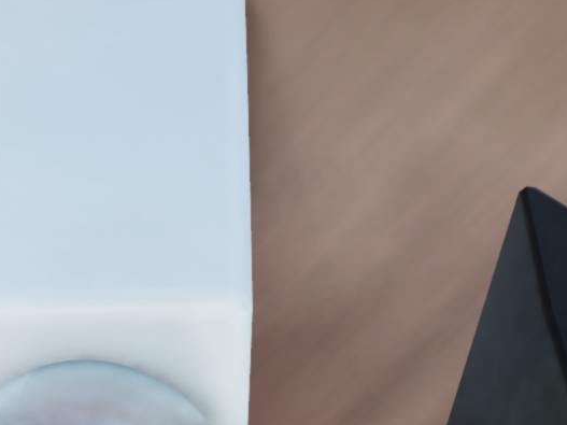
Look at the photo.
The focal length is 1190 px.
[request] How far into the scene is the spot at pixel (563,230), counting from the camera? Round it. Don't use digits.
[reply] ten centimetres
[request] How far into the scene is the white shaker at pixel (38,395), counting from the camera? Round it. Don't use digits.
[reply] nine centimetres
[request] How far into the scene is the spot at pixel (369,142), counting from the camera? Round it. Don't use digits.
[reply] fifteen centimetres
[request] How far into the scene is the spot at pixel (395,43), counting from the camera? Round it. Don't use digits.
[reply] fourteen centimetres
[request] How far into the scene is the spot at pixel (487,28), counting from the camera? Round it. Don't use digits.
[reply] fourteen centimetres
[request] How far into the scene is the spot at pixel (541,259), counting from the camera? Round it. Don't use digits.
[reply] nine centimetres
